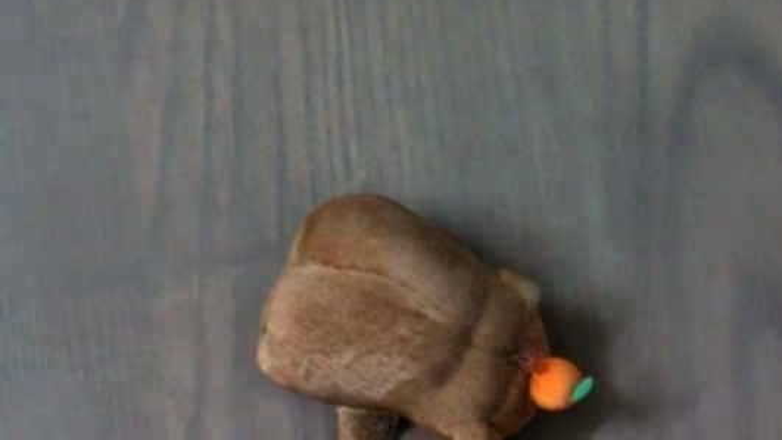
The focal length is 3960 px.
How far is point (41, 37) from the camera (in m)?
1.613
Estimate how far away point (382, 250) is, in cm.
151.5
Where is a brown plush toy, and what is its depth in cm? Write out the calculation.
Pixel: (471, 337)
Edges: (281, 272), (535, 411)
Span in the image = √((535 - 281)² + (411 - 272)²) = 290 px
True span ≈ 11.4 cm
Distance = focal length × true span / span in the image = 3960 × 11.4 / 290 = 155.7 cm
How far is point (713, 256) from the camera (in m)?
1.599
